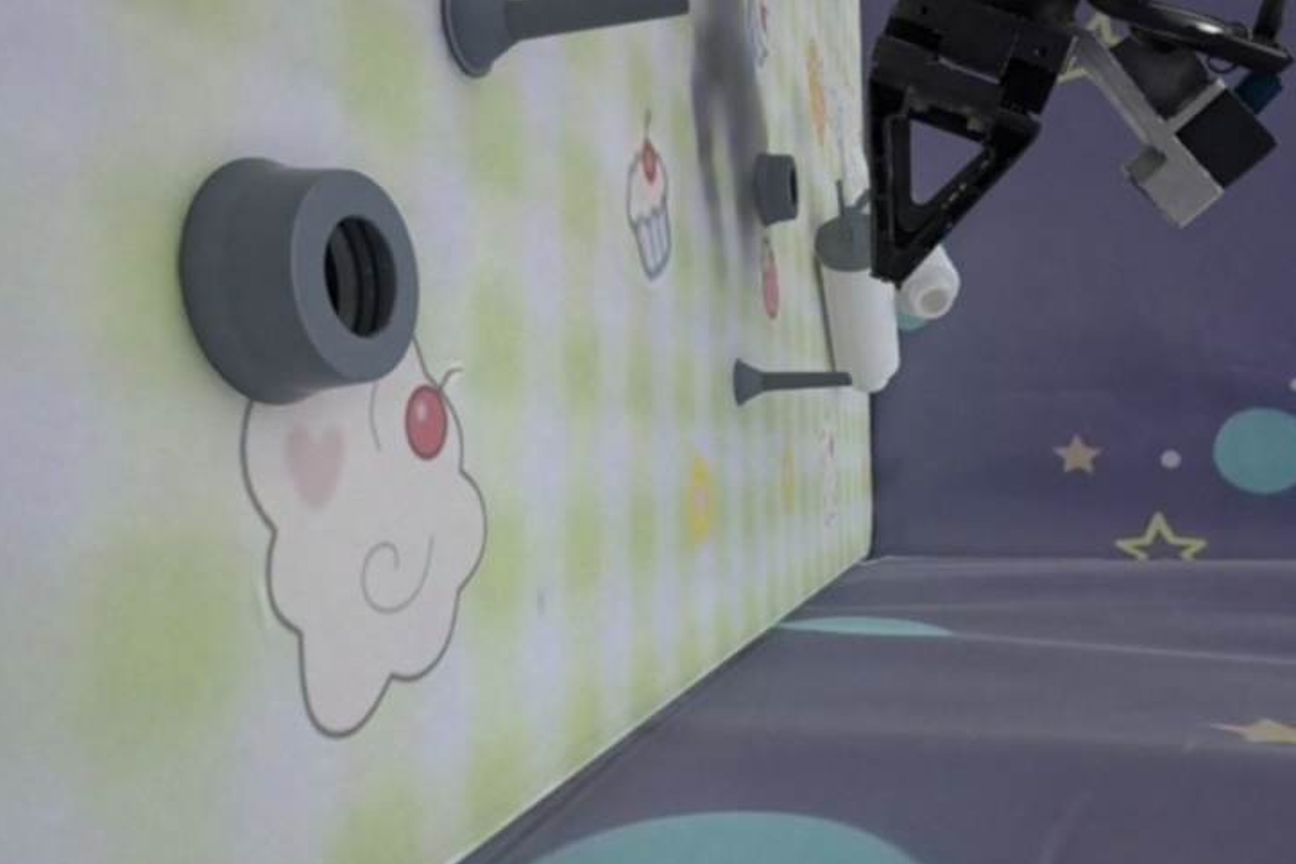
### What gripper opening do I need for the grey coupler ring at x=251, y=267?
[a] 2.2 centimetres [b] 3.5 centimetres
b

### Tell me the distance between the white cylinder at x=844, y=245 and the grey coupler ring at x=251, y=267.
[a] 98.7 centimetres [b] 51.8 centimetres
b

### camera to the white cylinder at x=844, y=245 distance pls
[a] 103.4 centimetres [b] 62.6 centimetres
b

